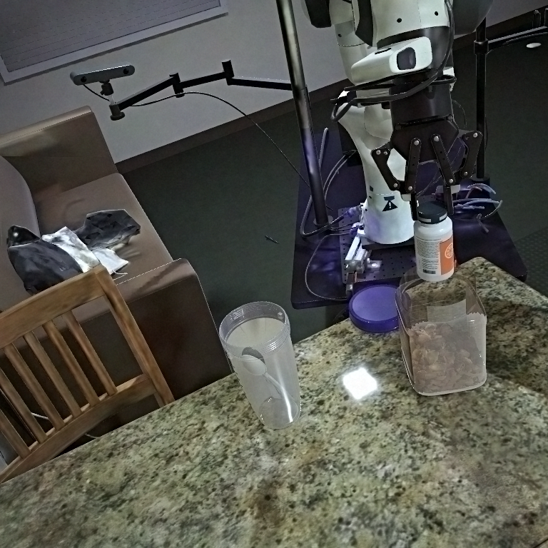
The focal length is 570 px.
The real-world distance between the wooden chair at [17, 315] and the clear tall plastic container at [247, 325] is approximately 61.1 cm.
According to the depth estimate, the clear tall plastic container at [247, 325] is 85.3 cm from the camera.
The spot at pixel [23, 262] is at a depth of 209.6 cm.
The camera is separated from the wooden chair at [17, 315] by 119.9 cm.
